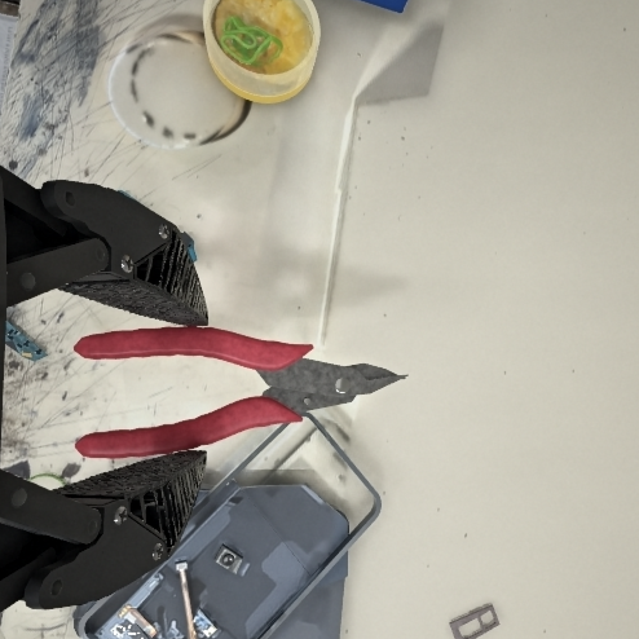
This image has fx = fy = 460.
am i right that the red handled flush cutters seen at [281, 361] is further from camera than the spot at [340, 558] No
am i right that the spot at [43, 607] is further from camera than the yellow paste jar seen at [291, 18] No
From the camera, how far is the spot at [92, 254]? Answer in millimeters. About 120 mm
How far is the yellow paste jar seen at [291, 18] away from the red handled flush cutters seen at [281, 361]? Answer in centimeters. About 21.0 cm
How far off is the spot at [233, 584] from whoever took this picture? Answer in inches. About 10.2 in
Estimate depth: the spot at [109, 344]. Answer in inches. About 7.5 in
